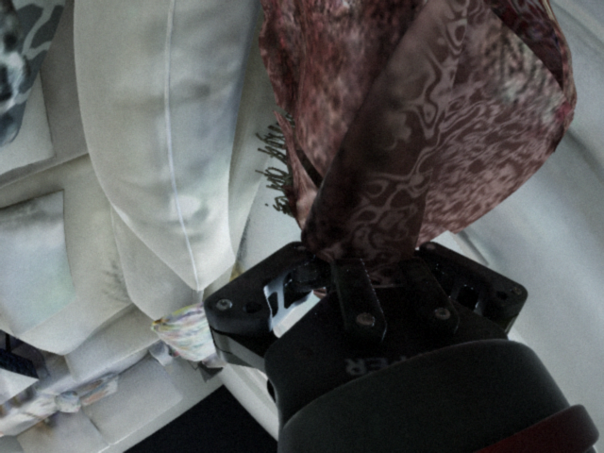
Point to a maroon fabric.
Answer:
(400, 135)

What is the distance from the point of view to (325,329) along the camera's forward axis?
0.078m

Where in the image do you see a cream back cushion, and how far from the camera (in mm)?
(158, 124), 237 mm

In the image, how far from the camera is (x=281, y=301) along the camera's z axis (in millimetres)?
110

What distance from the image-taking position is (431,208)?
16.3 cm

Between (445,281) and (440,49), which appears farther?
(445,281)

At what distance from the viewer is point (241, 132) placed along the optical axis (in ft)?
1.410

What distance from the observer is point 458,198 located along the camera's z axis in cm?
15.1

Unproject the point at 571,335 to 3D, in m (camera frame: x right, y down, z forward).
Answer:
(0.380, 0.154, 0.221)

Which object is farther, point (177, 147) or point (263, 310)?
point (177, 147)

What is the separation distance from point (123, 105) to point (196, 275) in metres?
0.350

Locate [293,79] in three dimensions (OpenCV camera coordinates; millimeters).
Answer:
(-6, -114, 188)

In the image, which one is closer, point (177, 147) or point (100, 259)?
point (177, 147)

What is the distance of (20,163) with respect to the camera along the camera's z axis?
303mm

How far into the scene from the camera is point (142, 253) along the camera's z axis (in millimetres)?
687

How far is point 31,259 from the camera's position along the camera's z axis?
42.6cm

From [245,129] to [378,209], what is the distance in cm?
39.3

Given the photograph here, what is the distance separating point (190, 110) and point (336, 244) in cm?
22.4

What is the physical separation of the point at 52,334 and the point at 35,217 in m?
0.647
